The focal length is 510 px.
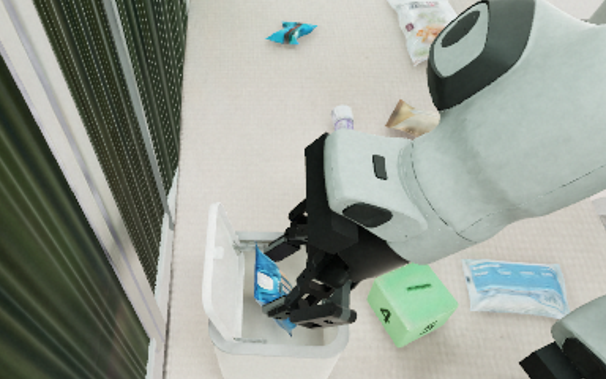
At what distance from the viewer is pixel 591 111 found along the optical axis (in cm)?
30.8

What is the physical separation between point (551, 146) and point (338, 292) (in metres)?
0.197

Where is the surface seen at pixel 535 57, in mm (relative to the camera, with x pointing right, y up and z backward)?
(139, 79, -349)

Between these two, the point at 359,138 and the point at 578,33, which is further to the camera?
the point at 359,138

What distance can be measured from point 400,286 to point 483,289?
138 mm

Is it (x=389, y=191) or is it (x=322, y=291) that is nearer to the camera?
(x=389, y=191)

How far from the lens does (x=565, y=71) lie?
1.050 feet

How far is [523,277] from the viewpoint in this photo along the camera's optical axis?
74.1 centimetres

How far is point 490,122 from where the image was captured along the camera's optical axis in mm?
341

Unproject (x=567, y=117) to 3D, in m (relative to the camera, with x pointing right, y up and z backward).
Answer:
(0.141, 0.038, -0.313)

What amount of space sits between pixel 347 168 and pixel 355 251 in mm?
83

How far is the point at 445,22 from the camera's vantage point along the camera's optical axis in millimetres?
1034

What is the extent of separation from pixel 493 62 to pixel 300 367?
0.338m

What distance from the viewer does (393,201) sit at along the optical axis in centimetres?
36.7

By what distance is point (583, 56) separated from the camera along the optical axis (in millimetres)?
319

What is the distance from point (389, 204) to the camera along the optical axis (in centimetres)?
36.4
